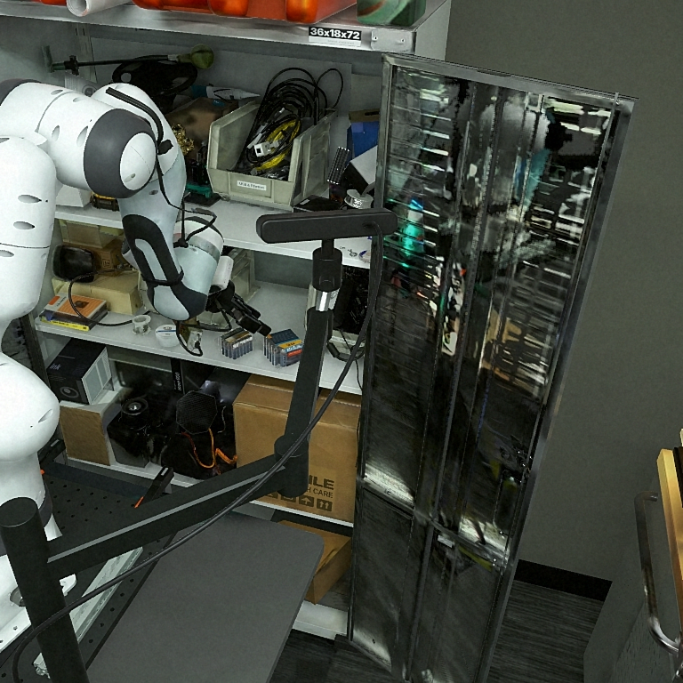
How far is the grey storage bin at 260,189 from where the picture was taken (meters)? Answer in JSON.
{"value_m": 1.50}
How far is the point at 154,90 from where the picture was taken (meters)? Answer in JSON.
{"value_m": 1.54}
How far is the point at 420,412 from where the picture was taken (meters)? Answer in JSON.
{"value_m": 1.43}
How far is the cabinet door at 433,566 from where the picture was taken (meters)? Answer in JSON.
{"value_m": 1.62}
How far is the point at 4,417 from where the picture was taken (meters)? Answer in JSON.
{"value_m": 0.76}
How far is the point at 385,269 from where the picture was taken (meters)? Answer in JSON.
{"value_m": 1.32}
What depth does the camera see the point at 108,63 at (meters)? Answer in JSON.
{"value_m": 1.61}
